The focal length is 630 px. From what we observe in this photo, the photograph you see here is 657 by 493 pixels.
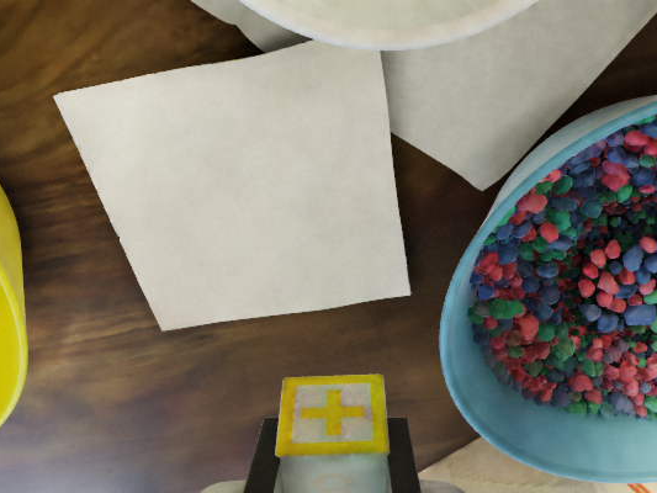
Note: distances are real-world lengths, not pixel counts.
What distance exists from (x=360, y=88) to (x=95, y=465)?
0.883 ft

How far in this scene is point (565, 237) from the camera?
22.6cm

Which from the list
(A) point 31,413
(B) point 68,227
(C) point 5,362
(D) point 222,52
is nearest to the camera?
(D) point 222,52

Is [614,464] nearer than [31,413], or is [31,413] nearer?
[614,464]

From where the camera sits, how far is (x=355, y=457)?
0.16 m

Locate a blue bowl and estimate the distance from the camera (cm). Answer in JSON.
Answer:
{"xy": [572, 438], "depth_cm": 26.7}

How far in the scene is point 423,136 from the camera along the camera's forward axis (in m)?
0.25

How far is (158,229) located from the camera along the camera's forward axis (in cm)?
27.1

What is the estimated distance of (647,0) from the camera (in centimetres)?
21.7

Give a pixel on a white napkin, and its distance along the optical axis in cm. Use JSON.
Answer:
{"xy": [313, 184], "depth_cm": 25.5}

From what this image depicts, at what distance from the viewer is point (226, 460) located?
361mm

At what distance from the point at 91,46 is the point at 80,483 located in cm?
26.2

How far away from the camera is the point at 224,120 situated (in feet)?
0.80

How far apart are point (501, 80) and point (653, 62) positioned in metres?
0.06

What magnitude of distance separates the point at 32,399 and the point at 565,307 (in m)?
0.27

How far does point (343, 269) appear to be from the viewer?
28.0cm

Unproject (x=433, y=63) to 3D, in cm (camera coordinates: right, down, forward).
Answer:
(3.9, -6.8, 23.0)

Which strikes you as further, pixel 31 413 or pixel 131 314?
pixel 31 413

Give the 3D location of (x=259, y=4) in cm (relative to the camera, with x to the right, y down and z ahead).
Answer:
(-1.2, -4.2, 10.9)
